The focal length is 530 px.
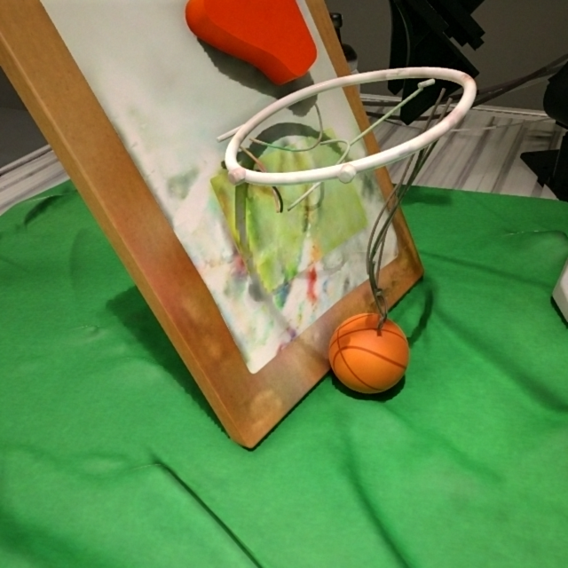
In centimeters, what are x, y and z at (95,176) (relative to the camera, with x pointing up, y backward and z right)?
(6.0, -29.9, -10.5)

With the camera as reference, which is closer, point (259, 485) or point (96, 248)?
point (259, 485)

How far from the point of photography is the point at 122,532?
0.33 meters

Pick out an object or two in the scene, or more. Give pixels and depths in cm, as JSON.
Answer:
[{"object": "cable", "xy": [561, 59], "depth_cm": 66.6}, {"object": "orange basketball", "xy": [369, 366], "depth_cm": 37.1}]

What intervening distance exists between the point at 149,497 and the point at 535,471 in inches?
9.77

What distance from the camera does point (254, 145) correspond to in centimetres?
37.3

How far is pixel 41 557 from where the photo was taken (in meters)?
0.32

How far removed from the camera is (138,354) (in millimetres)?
462

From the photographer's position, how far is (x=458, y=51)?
457 mm

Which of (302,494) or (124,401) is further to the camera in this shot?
(124,401)

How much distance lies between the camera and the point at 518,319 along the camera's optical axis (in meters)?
0.46

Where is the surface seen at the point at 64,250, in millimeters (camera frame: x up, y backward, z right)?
(38, -604, -248)

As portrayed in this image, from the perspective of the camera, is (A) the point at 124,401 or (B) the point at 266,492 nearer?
(B) the point at 266,492

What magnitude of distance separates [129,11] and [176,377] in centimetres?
26.4

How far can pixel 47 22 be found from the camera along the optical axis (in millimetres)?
282

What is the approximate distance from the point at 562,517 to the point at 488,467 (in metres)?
0.05

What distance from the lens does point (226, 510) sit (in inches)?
13.45

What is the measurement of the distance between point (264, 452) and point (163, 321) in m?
0.12
